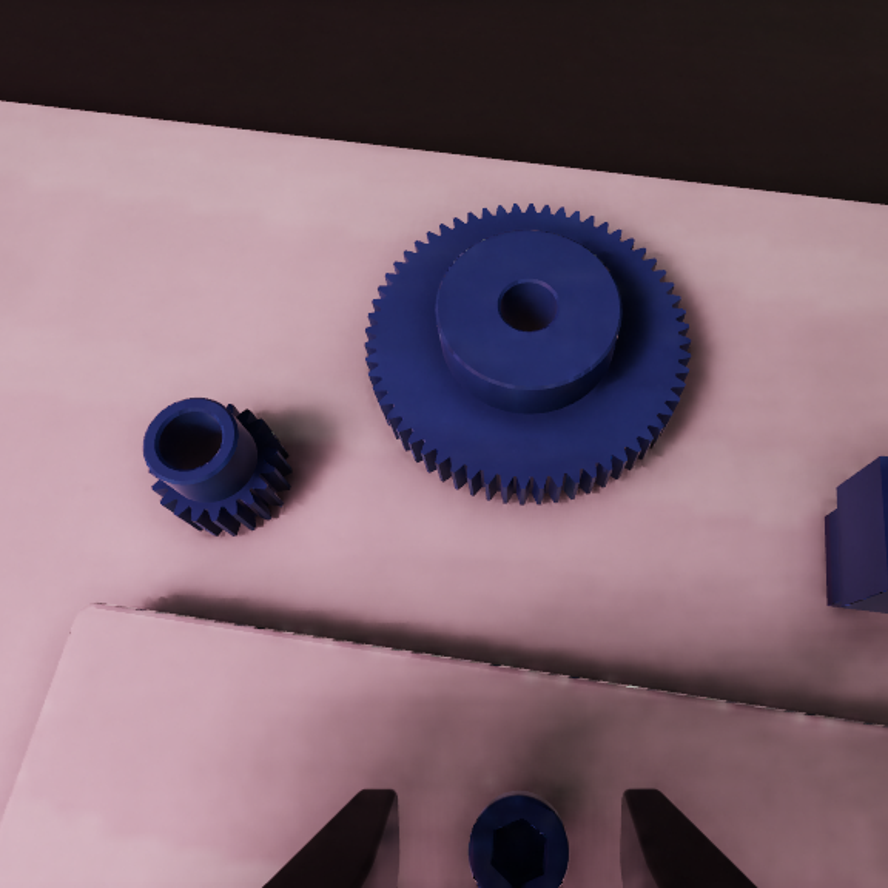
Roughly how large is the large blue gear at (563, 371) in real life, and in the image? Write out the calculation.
Real size ≈ 6.1 cm
Edges: (387, 283), (667, 423)
Size in the image = √((667 − 387)² + (423 − 283)²) = 313 px
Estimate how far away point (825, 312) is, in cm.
15.3
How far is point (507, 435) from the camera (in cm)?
13.1
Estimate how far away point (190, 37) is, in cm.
19.1
